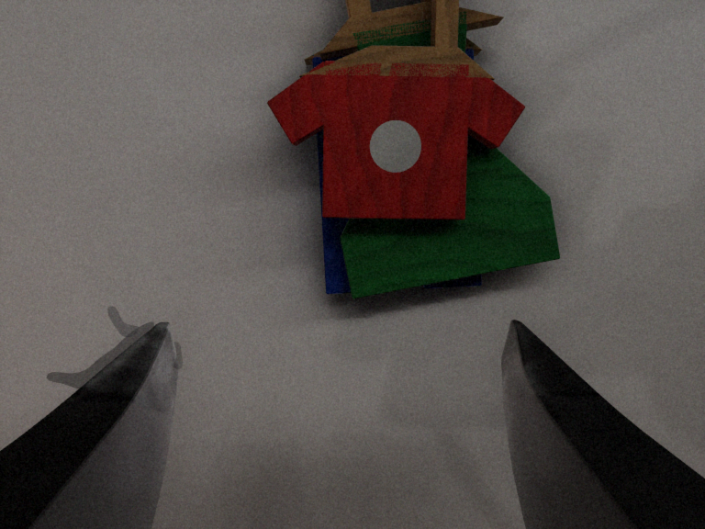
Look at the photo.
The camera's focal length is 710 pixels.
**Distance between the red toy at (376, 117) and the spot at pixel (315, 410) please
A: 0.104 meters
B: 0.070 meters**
B

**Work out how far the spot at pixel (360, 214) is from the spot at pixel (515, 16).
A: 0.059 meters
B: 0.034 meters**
A

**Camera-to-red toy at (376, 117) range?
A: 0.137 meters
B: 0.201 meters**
A

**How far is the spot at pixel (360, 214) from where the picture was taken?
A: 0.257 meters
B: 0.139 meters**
B

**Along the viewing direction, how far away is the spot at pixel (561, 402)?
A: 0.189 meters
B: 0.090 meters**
B

